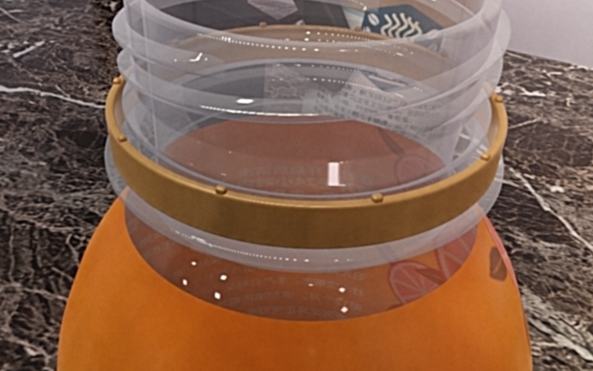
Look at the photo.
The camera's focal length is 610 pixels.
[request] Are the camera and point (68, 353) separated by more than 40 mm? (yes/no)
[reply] Yes
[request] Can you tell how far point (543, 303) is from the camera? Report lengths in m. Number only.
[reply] 0.279
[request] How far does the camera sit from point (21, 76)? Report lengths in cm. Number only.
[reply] 46.5
